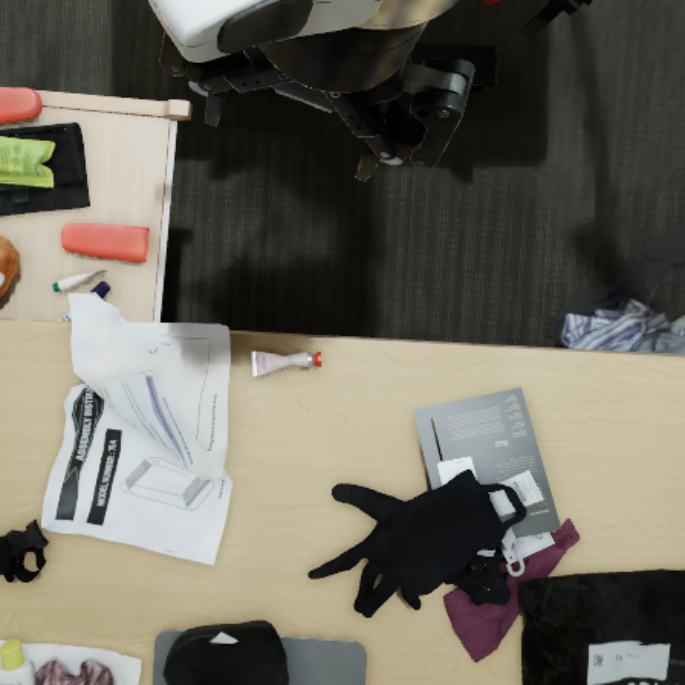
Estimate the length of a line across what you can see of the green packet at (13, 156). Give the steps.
Actual size ≈ 5.5 cm
Opposite edges: (12, 184), (15, 139)
Apparent size = sqrt((15 - 12)^2 + (184 - 139)^2) = 45 px
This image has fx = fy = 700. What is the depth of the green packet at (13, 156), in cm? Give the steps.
Depth = focal length * actual size / apparent size = 700 * 5.5 / 45 = 85.6 cm
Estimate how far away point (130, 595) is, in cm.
82.3
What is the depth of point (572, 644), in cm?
78.5
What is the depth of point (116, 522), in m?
0.809
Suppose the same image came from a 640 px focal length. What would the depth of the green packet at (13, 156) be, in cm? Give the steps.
Depth = focal length * actual size / apparent size = 640 * 5.5 / 45 = 78.2 cm
